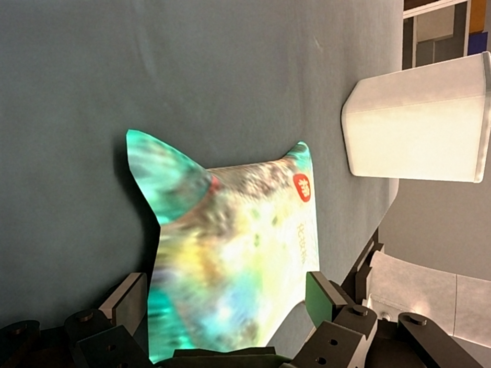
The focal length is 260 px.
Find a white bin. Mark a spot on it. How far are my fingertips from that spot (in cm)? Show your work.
Where the fingertips would meet: pixel (227, 283), depth ≈ 14.7 cm
White bin: pixel (450, 110), depth ≈ 30.3 cm
Forward = object depth - fingertip depth = 30.3 - 14.7 = 15.6 cm
Right of the fingertips ≈ 24.7 cm
Down from the fingertips ≈ -14.2 cm
Straight-line distance = √(forward² + right² + down²) = √(15.6² + 24.7² + (-14.2)²) = 32.5 cm
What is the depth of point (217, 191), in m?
0.143
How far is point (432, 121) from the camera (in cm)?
32.0
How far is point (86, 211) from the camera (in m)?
0.119
